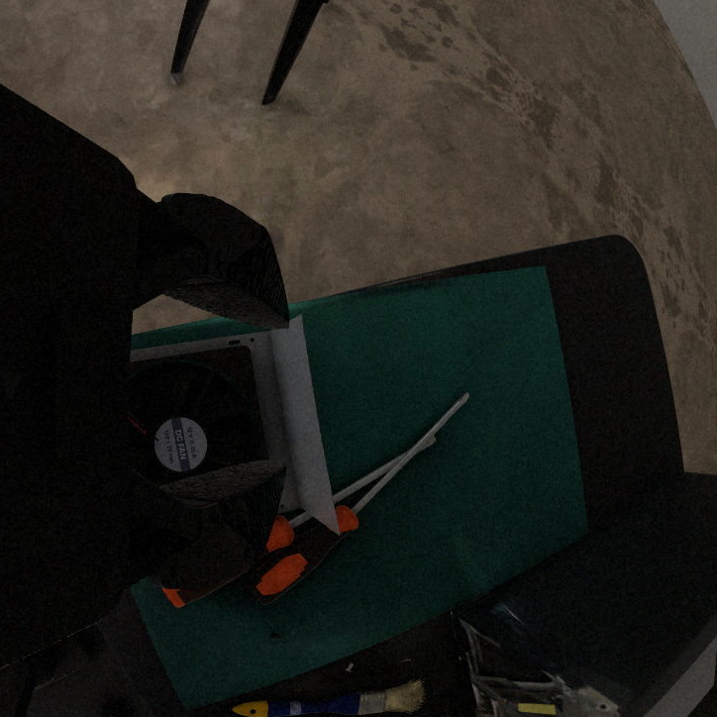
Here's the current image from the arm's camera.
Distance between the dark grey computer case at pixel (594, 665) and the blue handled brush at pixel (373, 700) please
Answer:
about 20 centimeters
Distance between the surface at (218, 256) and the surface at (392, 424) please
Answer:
about 30 centimeters
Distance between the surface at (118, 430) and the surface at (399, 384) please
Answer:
about 35 centimeters
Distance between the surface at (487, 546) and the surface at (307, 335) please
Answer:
about 27 centimeters
